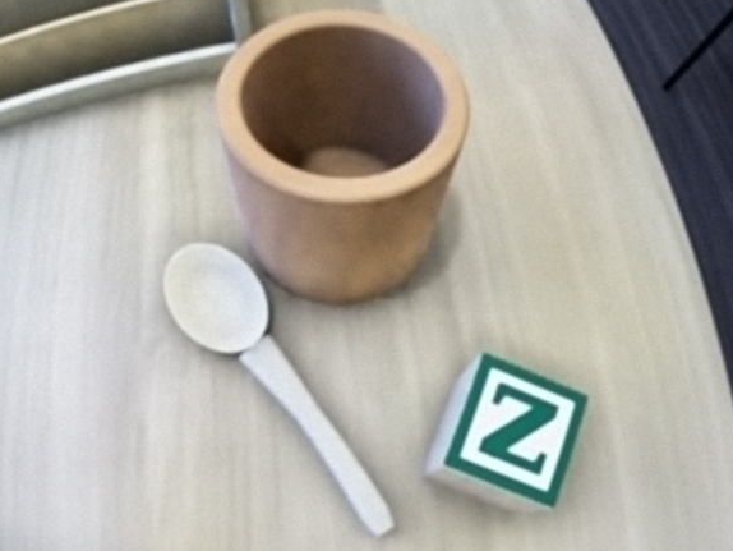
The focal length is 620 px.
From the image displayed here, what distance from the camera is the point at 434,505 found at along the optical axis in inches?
6.04

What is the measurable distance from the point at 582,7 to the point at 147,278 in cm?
20.3

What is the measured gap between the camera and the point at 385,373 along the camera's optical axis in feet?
0.547

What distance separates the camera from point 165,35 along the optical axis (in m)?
0.197

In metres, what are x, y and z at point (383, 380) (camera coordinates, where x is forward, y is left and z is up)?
(0.166, -0.005, -0.028)

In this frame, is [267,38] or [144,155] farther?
[144,155]

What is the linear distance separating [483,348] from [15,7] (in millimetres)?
194

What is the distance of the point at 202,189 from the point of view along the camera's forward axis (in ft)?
0.610

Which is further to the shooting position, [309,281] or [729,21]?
[729,21]

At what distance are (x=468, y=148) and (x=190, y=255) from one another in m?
0.095

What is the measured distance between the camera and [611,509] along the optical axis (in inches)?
6.14

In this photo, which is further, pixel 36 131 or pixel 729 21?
pixel 729 21

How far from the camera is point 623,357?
17.4 cm

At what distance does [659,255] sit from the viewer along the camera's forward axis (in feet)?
0.623

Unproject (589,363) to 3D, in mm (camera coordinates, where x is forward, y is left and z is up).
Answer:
(173, -66, -24)

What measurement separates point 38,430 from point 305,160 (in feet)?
0.367

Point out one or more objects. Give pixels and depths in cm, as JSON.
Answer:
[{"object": "wooden spoon", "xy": [219, 302], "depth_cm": 16.8}, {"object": "brown cup", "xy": [333, 148], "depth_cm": 18.8}, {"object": "toy block", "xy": [534, 431], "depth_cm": 13.4}]

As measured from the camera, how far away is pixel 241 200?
0.466 feet
